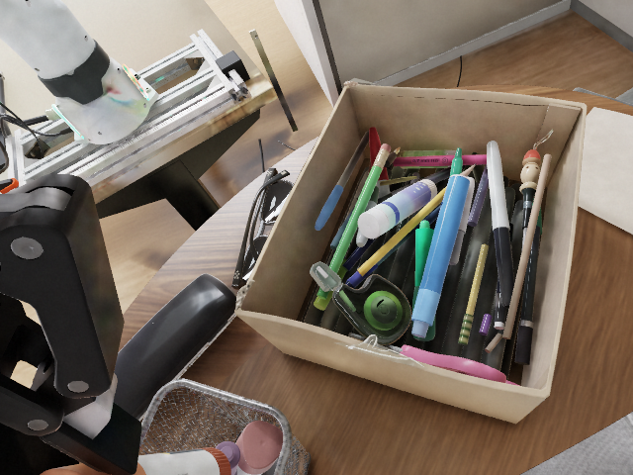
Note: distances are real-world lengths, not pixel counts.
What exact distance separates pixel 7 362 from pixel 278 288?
0.23 meters

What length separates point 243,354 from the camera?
1.304 feet

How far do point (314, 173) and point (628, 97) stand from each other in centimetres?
107.1

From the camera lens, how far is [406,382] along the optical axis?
308 millimetres

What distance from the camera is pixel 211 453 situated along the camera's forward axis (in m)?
0.22

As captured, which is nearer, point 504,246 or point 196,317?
point 504,246

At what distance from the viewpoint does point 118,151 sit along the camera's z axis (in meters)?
0.84

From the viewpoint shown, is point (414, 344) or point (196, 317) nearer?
point (414, 344)

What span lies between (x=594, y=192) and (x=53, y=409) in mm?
434

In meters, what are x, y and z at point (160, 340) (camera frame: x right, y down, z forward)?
(-0.137, 0.091, 0.384)

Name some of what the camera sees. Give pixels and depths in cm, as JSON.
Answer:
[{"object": "yellow pencil", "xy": [425, 210], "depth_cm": 35.3}, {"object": "mesh pencil cup", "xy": [303, 457], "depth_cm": 30.5}, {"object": "correction tape dispenser", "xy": [386, 304], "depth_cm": 32.7}, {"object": "wooden pencil", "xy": [518, 285], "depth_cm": 30.4}, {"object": "marker", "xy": [497, 217], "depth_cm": 33.5}, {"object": "blue highlighter", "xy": [420, 310], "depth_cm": 31.0}]

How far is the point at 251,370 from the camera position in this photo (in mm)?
388

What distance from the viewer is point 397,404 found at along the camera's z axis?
13.50 inches

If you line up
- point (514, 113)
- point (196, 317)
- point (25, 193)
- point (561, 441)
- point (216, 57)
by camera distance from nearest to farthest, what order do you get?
point (25, 193) → point (561, 441) → point (514, 113) → point (196, 317) → point (216, 57)

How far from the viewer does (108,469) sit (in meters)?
0.15

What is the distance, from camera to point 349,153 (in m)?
0.43

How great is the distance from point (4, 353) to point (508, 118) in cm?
36.8

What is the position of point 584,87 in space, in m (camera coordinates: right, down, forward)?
(1.043, -0.583, 1.637)
